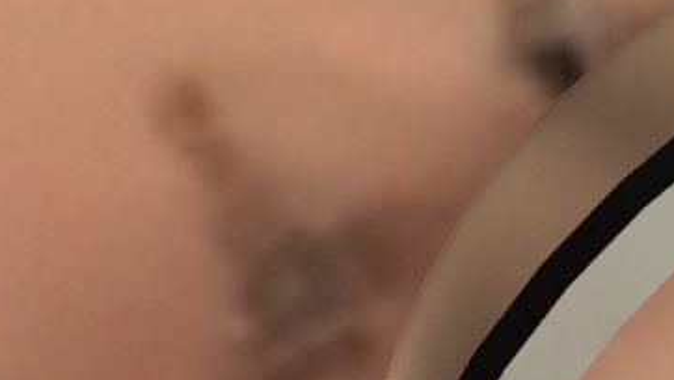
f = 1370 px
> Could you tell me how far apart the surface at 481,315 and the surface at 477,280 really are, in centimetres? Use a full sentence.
Going straight from the surface at 481,315 to the surface at 477,280 covers 0.6 cm.
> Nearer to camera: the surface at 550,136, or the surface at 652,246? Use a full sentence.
Of the surface at 550,136 and the surface at 652,246, the lower depth value goes to the surface at 652,246.
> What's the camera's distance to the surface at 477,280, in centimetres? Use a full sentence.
From the viewpoint of this photo, the surface at 477,280 is 6.9 cm away.
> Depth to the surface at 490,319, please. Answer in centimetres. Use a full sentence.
The surface at 490,319 appears at a camera distance of 6.0 cm.
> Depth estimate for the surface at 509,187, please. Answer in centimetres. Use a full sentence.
The camera is separated from the surface at 509,187 by 7.8 cm.
